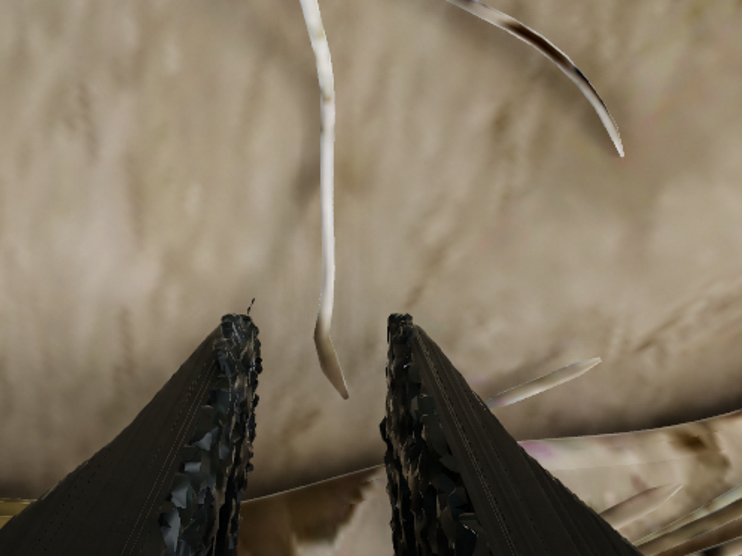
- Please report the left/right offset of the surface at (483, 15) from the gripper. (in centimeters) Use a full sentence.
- The lateral offset of the surface at (483, 15) from the gripper fingertips is 2.4 centimeters right.
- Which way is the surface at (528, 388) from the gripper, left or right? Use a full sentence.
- For alignment with the surface at (528, 388), the direction of travel is right.
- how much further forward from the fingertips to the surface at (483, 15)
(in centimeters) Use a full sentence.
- Looking down the gripper's axis, the fingertips are behind the surface at (483, 15) by 3.1 centimeters.
